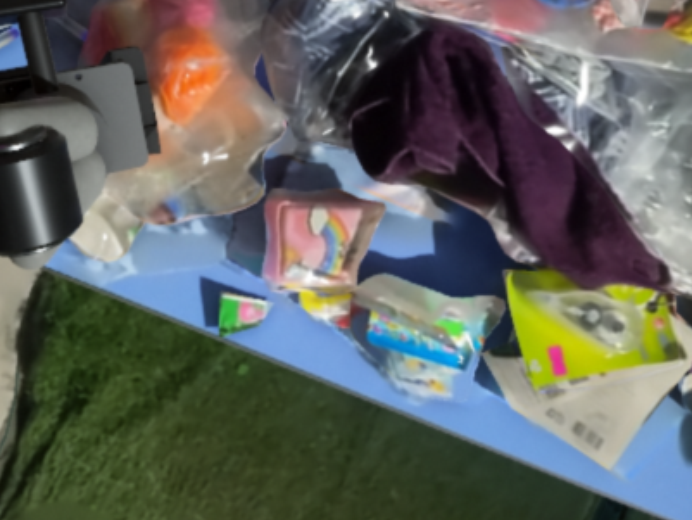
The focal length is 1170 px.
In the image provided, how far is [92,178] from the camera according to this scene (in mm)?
645

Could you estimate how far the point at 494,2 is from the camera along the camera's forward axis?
850 mm

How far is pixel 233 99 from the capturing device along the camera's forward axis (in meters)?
0.858

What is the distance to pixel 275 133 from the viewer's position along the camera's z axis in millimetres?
894

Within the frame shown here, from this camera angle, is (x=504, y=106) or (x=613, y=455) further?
(x=613, y=455)

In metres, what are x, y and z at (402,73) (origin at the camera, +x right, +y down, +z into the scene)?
(0.042, -0.137, 0.860)

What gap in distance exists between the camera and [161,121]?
85.0cm

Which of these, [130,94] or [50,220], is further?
[130,94]

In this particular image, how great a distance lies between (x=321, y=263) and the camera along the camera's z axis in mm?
885

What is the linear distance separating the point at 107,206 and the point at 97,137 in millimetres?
235

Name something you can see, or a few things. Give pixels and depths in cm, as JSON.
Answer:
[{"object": "pink rainbow case", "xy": [337, 223], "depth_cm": 88.8}, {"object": "lime green white packet", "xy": [608, 344], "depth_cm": 90.1}]

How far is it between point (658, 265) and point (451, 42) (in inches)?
9.43

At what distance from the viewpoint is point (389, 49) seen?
2.872 feet

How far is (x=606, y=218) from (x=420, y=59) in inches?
7.49

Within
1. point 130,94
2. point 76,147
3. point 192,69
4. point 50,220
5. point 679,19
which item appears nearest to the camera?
point 50,220

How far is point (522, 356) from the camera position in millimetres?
912

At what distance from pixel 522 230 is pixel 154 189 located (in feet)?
0.922

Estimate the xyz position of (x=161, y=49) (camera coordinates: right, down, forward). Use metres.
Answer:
(-0.130, -0.149, 0.836)
